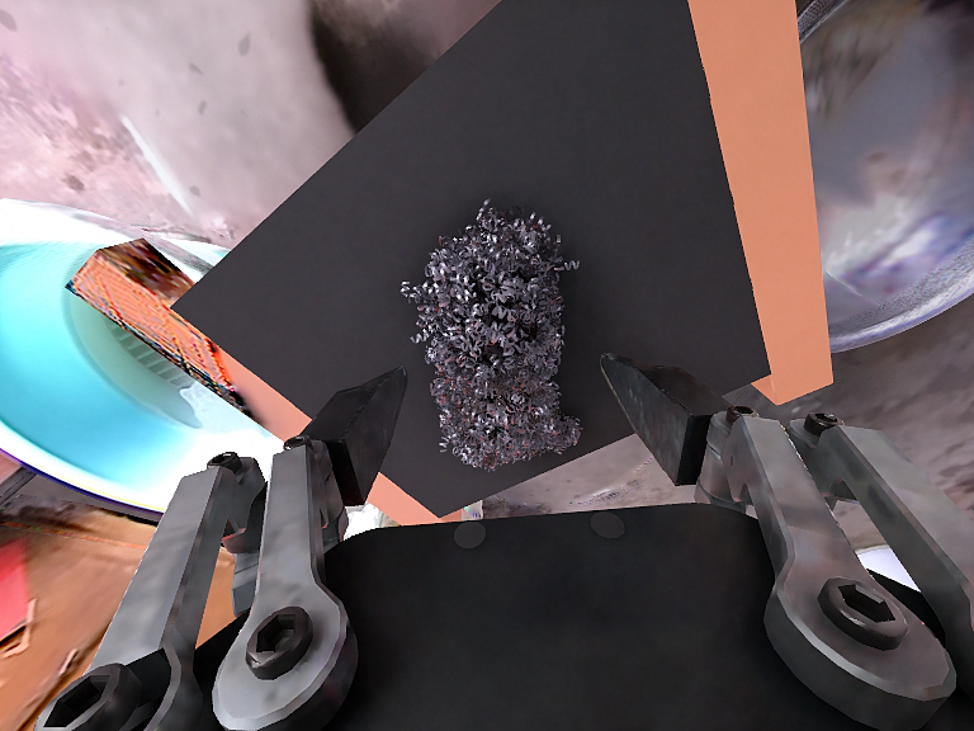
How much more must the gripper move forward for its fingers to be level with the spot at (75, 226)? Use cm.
15.5 centimetres.
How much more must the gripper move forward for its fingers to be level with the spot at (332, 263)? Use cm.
1.3 centimetres.
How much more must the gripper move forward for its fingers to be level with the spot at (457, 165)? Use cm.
0.8 centimetres.
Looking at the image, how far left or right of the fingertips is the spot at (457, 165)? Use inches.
0.7 inches to the left.
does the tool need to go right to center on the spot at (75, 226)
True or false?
False.
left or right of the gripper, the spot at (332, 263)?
Left.
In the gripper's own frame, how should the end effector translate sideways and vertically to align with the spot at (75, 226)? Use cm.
32.5 centimetres to the left, then 5.3 centimetres up.
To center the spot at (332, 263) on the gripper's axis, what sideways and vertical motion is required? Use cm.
6.9 centimetres to the left, then 3.9 centimetres up.
